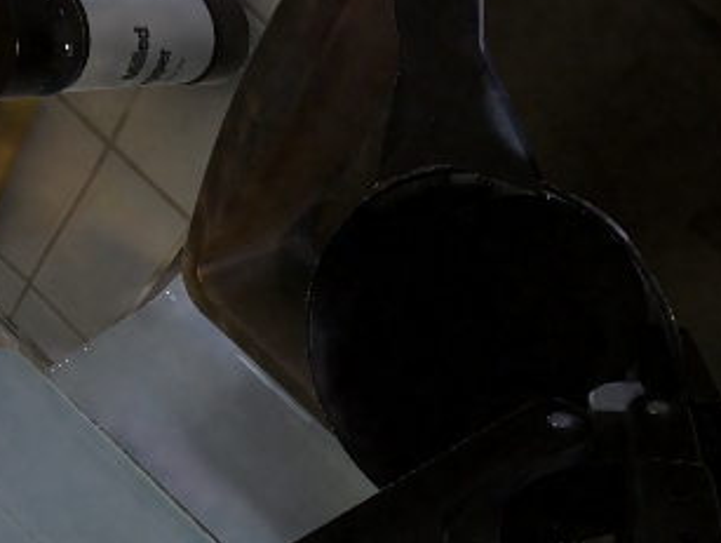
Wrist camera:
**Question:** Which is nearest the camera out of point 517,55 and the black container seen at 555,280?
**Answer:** Should be the black container seen at 555,280.

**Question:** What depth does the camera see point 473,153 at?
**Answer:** The camera is 14.5cm from point 473,153.

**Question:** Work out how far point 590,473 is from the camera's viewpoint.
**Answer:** Looks like 11.3cm.

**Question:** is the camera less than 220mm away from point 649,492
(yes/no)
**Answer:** Yes.

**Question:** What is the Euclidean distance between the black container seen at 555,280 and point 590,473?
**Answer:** roughly 8.5cm

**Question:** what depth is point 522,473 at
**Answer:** Estimated at 10.7cm.

